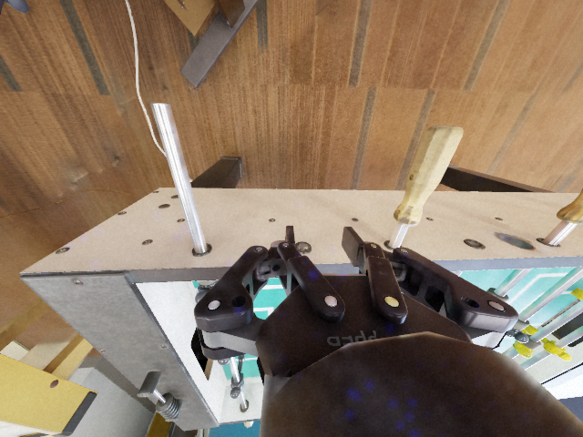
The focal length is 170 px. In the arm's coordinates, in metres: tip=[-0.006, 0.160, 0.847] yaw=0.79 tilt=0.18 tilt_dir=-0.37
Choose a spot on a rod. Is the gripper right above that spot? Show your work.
Rod: pixel (433, 153)
Where the gripper would land: (282, 139)
Gap right in the image ≈ 0.139 m
Gap up in the image ≈ 0.070 m (as if seen from straight overhead; perspective puts the point's pixel below the landing spot)
Image right, in the arm's axes = (cos(yaw), sin(yaw)) = (cos(0.79), sin(0.79)) = (0.704, 0.710)
Image up, in the arm's axes = (-sin(yaw), cos(yaw)) = (-0.710, 0.704)
Move = gap right × image right + gap up × image up = 0.139 × (0.704, 0.710) + 0.070 × (-0.710, 0.704) = (0.048, 0.148) m
New position = tip + move = (-0.006, 0.160) + (0.048, 0.148) = (0.042, 0.308) m
Length of the move = √(0.048² + 0.148²) = 0.156 m
Lined up (within 0.02 m)? 0.156 ≥ 0.02, so no
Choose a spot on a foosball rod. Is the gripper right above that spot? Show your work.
Foosball rod: pixel (562, 230)
Where the gripper would land: (282, 139)
Gap right in the image ≈ 0.442 m
Gap up in the image ≈ -0.048 m
Image right, in the arm's axes = (cos(yaw), sin(yaw)) = (cos(0.79), sin(0.79)) = (0.704, 0.710)
Image up, in the arm's axes = (-sin(yaw), cos(yaw)) = (-0.710, 0.704)
Move = gap right × image right + gap up × image up = 0.442 × (0.704, 0.710) + (-0.048) × (-0.710, 0.704) = (0.345, 0.280) m
New position = tip + move = (-0.006, 0.160) + (0.345, 0.280) = (0.339, 0.440) m
Length of the move = √(0.345² + 0.280²) = 0.444 m
Lined up (within 0.02 m)? 0.444 ≥ 0.02, so no
